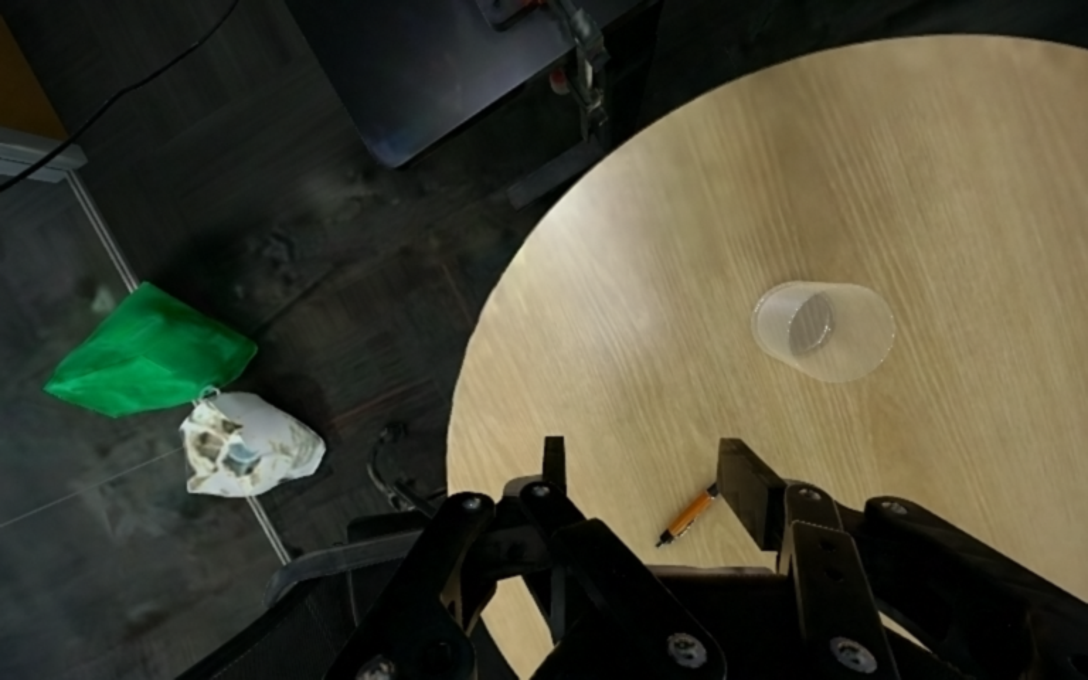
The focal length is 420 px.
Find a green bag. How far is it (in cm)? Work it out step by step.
Pixel: (132, 366)
Edge pixels: (124, 414), (185, 304)
Size in pixels = √((185 − 124)² + (414 − 304)²) = 126 px
Real size ≈ 35.5 cm
Distance from the camera = focal length × real size / size in pixels = 420 × 35.5 / 126 = 118.3 cm
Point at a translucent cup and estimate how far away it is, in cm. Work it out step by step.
Pixel: (852, 333)
Edge pixels: (820, 379), (825, 283)
Size in pixels = √((825 − 820)² + (379 − 283)²) = 96 px
Real size ≈ 8.3 cm
Distance from the camera = focal length × real size / size in pixels = 420 × 8.3 / 96 = 36.3 cm
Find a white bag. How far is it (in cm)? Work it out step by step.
Pixel: (255, 456)
Edge pixels: (245, 497), (257, 395)
Size in pixels = √((257 − 245)² + (497 − 395)²) = 103 px
Real size ≈ 31.0 cm
Distance from the camera = focal length × real size / size in pixels = 420 × 31.0 / 103 = 126.4 cm
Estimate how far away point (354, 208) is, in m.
1.216
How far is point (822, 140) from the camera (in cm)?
39.8
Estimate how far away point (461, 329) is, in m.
1.236
